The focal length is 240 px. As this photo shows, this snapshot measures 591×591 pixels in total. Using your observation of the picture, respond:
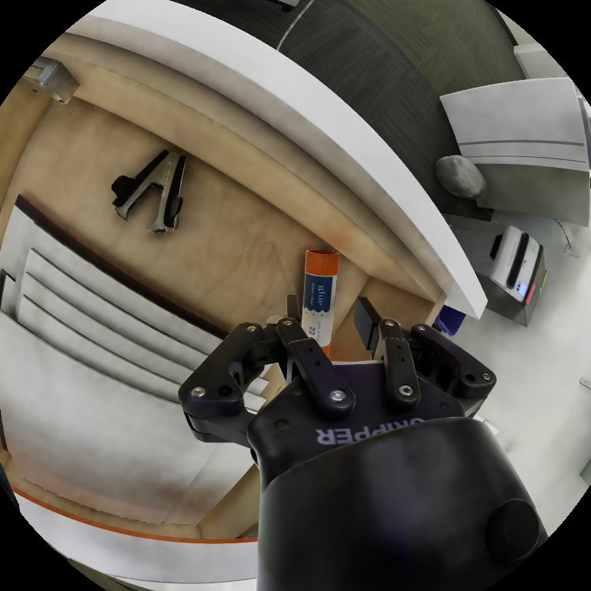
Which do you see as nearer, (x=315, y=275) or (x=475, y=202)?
(x=315, y=275)

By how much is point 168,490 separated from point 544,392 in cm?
153.3

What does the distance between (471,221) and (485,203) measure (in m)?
0.573

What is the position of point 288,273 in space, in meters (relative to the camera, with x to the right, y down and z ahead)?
(-0.005, -0.018, 0.199)

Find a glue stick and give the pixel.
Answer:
(323, 313)

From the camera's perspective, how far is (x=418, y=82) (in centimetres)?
89.2

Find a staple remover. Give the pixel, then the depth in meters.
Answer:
[166, 161], 0.125 meters

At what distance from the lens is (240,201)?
0.543ft

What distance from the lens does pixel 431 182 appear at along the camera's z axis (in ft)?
3.702

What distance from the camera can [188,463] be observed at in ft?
0.611

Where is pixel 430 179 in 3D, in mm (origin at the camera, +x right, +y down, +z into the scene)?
(770, -660, 1120)

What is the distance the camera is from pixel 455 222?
1.051 m

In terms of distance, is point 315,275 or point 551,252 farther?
point 551,252

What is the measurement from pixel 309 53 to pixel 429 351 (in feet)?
4.004

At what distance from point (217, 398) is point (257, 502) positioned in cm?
23.3

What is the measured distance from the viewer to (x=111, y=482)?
0.517ft

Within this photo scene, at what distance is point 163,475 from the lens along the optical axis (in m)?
0.180

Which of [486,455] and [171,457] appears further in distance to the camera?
[171,457]

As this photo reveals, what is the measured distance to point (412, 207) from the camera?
0.318ft
